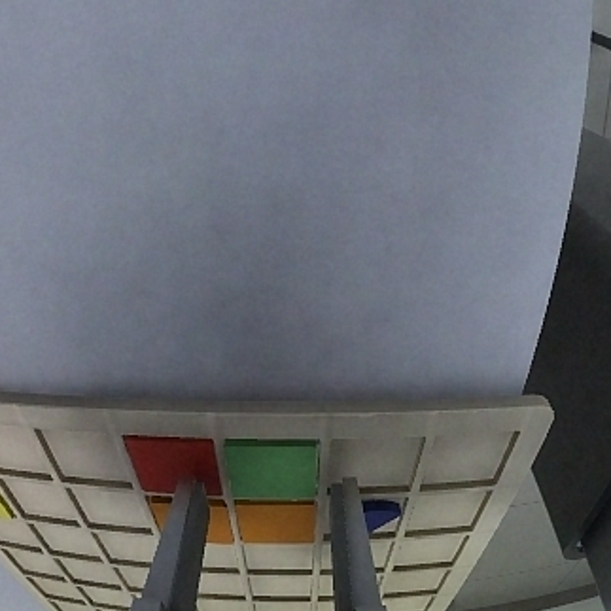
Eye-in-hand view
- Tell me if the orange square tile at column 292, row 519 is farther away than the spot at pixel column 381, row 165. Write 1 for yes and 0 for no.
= 1
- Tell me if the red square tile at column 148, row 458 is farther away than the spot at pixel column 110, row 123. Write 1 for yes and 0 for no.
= 1
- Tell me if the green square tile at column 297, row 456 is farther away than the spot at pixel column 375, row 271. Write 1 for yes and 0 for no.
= 1
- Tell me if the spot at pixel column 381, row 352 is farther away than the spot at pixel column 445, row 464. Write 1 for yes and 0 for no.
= 0
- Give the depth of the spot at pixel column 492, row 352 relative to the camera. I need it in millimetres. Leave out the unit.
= 122
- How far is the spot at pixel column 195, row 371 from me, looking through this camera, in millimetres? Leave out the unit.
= 124
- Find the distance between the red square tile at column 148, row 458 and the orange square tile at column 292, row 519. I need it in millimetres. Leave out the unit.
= 51
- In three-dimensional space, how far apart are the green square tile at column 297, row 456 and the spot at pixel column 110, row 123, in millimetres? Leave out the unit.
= 96
